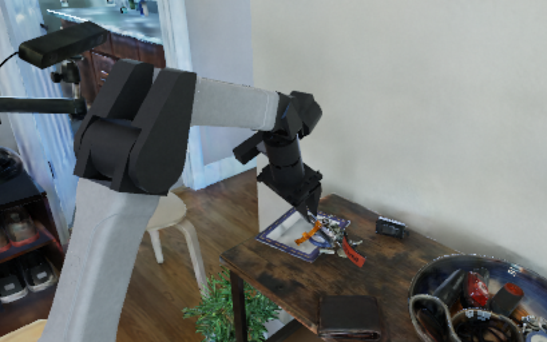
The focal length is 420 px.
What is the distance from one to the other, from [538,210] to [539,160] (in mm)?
91

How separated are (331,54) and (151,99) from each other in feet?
1.971

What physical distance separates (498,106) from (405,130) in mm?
195

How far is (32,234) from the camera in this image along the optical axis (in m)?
1.773

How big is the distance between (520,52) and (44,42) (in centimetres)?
74.8

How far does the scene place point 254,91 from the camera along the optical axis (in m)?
0.556

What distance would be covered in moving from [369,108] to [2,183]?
1.509 m

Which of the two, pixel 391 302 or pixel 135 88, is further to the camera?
pixel 391 302

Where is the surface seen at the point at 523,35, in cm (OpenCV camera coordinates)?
(39.3, -21.3, 62.0)

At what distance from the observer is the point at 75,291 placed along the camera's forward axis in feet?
1.378

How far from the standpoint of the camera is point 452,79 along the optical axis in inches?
28.74

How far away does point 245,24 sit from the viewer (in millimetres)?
2451

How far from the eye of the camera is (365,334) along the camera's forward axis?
0.640 meters

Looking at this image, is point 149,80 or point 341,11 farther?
point 341,11

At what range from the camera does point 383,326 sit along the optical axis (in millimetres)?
667

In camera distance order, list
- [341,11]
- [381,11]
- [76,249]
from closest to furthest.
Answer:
[76,249] → [381,11] → [341,11]

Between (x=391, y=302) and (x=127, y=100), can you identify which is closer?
(x=127, y=100)

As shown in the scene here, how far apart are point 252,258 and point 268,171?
19.0cm

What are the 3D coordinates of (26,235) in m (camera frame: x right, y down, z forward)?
(-0.960, 0.257, 1.757)

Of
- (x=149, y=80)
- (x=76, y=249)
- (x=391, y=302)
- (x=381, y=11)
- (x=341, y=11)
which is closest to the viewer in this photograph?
(x=76, y=249)

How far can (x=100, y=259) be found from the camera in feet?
1.373

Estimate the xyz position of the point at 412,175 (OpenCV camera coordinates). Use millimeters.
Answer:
(298, 10, 861)

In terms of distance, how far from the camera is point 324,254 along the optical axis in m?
0.839
